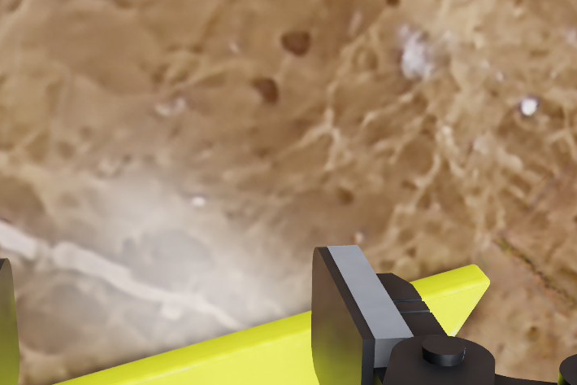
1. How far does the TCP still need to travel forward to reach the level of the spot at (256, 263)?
0.053 metres
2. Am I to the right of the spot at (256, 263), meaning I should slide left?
no
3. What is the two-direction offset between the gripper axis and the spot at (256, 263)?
right: 0.020 metres; down: 0.012 metres
